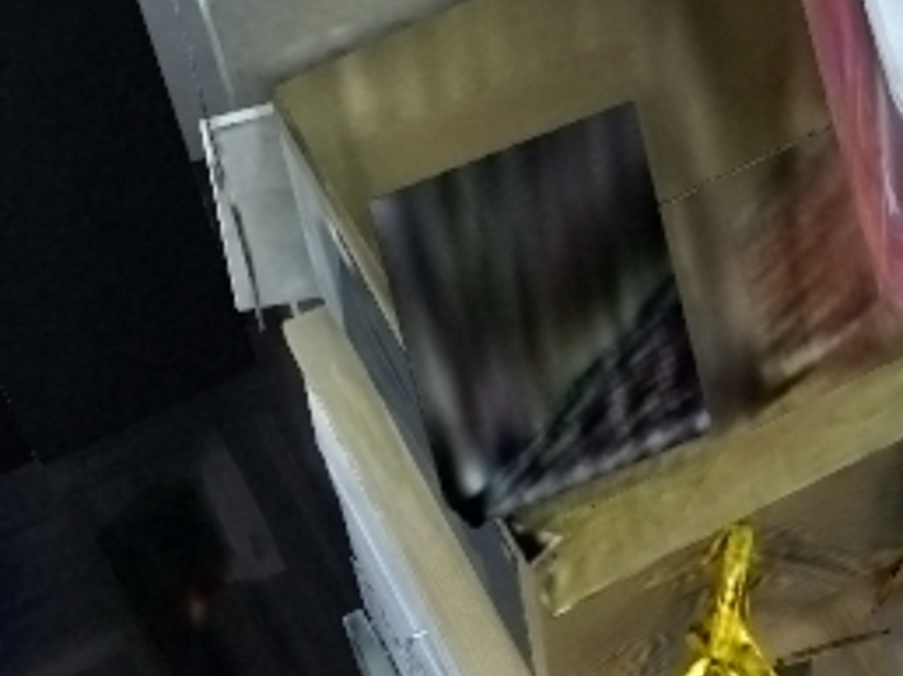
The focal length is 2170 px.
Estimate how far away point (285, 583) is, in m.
3.264
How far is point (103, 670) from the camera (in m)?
3.223
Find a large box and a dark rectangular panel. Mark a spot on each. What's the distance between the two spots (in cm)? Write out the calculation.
Large box: at (596, 569), depth ≈ 185.8 cm
Dark rectangular panel: at (596, 387), depth ≈ 195.1 cm
Offset in the image plane ≈ 15.9 cm
Depth offset = 195.1 - 185.8 = 9.3 cm
Distance = √(offset in the image plane² + depth offset²) = √(15.9² + 9.3²) = 18.4 cm
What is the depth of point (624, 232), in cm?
203.8
